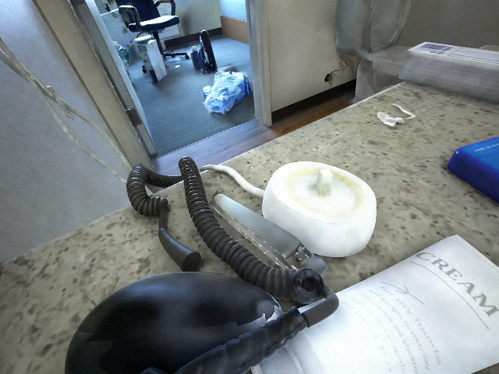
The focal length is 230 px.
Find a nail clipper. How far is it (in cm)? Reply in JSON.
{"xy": [277, 248], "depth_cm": 11.1}
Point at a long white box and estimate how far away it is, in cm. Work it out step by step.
Pixel: (447, 71)
Endpoints: (448, 91), (459, 46)
Apparent size = √((459 − 448)² + (91 − 46)²) = 46 px
Actual size ≈ 4.3 cm
Depth = focal length × actual size / apparent size = 230 × 4.3 / 46 = 21.5 cm
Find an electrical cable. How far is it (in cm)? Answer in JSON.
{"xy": [38, 89], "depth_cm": 19.1}
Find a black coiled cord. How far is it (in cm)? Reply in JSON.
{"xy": [269, 284], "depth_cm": 9.6}
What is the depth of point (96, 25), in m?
1.119
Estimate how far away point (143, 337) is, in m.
0.065
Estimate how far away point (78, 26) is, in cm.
98.8
